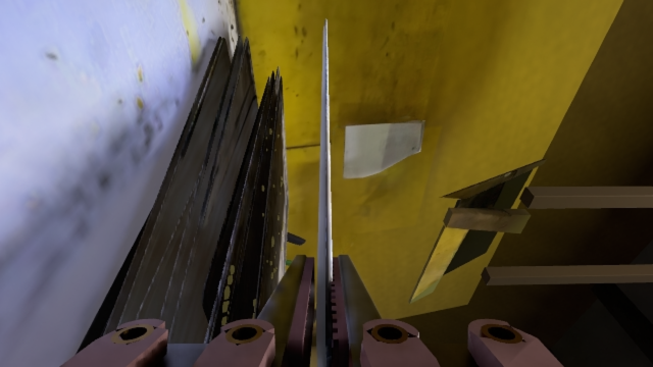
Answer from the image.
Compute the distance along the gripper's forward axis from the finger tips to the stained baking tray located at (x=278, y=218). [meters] 0.36
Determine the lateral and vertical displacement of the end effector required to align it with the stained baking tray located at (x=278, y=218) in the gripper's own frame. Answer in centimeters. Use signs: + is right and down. [-7, 4]
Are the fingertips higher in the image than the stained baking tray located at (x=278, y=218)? no
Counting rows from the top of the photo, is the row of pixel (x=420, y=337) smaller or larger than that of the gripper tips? larger
